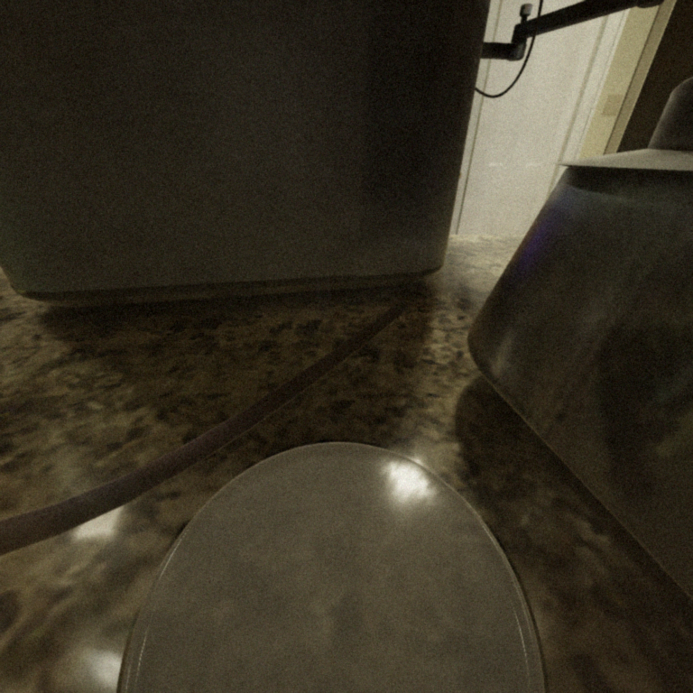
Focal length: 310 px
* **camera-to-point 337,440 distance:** 101 millimeters.
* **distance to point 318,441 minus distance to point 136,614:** 38 millimeters.
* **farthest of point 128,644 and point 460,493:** Point 460,493.
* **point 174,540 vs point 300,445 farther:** Point 300,445.
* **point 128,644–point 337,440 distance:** 63 millimeters.
